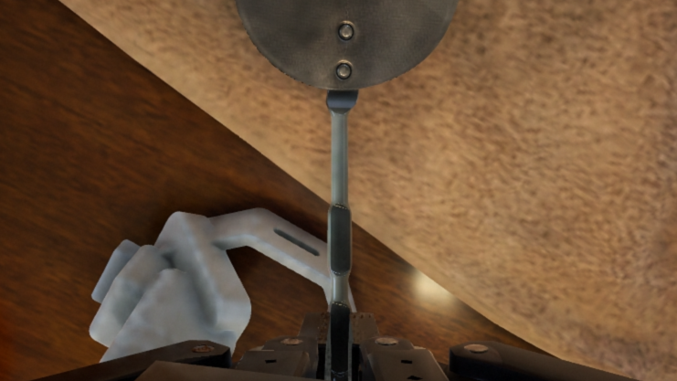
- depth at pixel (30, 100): 27 centimetres
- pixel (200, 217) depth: 27 centimetres
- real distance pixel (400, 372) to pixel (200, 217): 18 centimetres
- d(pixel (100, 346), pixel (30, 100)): 12 centimetres
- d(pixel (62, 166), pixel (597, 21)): 22 centimetres
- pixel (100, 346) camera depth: 32 centimetres
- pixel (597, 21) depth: 24 centimetres
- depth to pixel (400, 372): 11 centimetres
